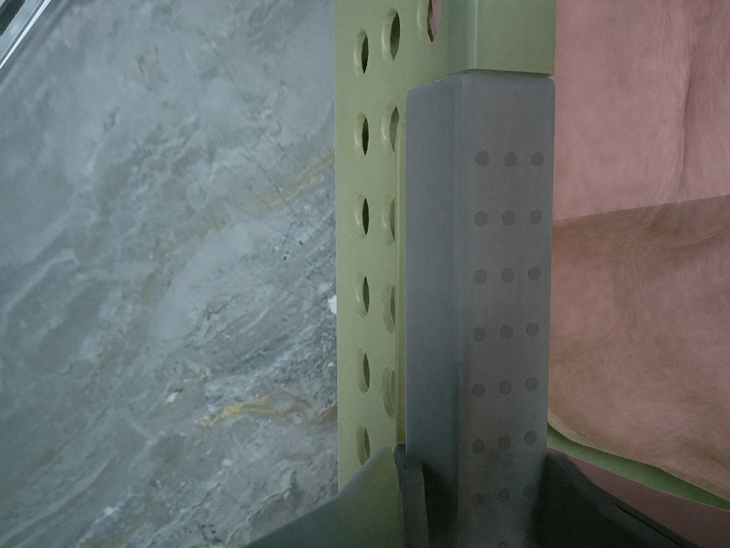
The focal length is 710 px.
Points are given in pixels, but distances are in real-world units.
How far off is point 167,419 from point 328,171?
0.117 metres

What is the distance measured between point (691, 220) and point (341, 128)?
68 mm

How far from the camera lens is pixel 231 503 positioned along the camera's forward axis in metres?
0.291

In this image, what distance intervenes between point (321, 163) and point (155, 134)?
6.5 centimetres

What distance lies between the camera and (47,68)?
252 mm

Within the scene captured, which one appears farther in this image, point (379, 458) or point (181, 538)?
point (181, 538)

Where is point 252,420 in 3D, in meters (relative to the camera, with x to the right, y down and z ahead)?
(-0.046, 0.059, 0.290)

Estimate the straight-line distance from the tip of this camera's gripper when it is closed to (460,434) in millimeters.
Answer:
30

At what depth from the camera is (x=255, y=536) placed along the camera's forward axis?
29.6 cm

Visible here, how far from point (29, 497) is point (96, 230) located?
10.2cm

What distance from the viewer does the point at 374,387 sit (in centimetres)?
13.0

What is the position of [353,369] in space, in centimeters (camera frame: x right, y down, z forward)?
(-0.2, 1.9, 14.3)

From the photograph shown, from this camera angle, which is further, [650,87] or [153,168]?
[153,168]

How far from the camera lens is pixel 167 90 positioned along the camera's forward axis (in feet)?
0.873

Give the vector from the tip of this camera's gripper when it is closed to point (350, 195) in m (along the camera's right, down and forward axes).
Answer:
(-0.016, -0.046, 0.038)

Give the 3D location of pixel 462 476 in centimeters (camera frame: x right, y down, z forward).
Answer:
(1.0, 2.1, 7.5)

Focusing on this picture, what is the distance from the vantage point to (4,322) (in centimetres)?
25.6

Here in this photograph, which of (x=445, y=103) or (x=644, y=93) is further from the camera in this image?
(x=644, y=93)

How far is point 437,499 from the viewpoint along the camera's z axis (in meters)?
0.080

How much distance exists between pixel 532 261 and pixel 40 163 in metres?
0.226

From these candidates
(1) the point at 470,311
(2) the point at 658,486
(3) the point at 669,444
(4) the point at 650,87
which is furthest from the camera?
(2) the point at 658,486

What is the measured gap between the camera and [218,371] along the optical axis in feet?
0.929

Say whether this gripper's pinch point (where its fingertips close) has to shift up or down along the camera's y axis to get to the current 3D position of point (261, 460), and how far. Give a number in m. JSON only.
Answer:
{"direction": "down", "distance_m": 0.046}

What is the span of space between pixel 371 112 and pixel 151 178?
163mm

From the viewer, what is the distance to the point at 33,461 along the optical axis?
0.866 feet

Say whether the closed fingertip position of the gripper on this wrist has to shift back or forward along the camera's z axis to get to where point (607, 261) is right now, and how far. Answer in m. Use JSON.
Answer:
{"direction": "forward", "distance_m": 0.027}

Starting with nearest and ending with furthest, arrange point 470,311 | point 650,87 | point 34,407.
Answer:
point 470,311 → point 650,87 → point 34,407
